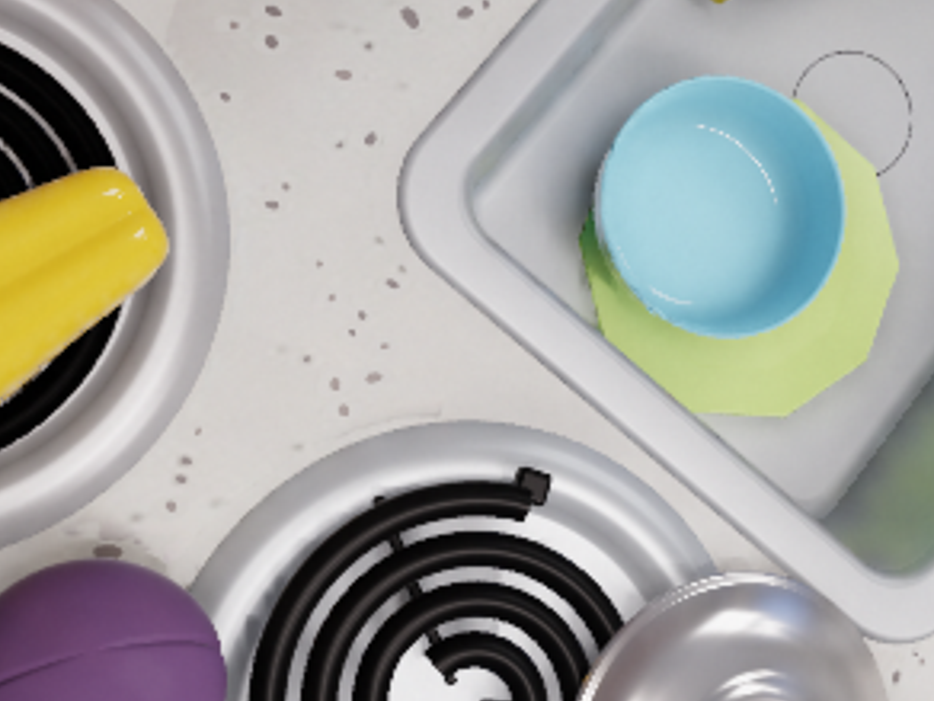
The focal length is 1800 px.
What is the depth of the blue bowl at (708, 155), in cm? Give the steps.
True span ≈ 7.4 cm
Opposite edges: (665, 319), (778, 93)
Span in the image = √((778 - 665)² + (319 - 93)²) = 253 px
Distance = focal length · true span / span in the image = 1800 · 7.4 / 253 = 52.6 cm
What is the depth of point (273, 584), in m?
0.43
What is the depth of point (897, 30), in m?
0.57
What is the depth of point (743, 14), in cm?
55.8
